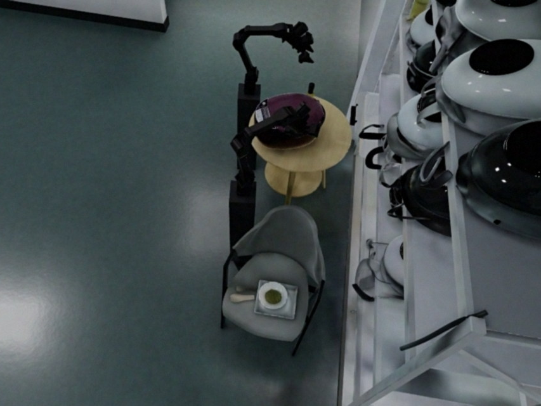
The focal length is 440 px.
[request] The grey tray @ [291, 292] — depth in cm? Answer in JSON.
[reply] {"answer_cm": 232}
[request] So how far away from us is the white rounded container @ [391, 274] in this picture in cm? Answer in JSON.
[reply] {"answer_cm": 199}
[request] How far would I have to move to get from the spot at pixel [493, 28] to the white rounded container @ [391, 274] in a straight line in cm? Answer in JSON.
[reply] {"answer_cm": 105}
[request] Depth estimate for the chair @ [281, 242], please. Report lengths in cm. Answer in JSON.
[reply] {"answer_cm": 241}
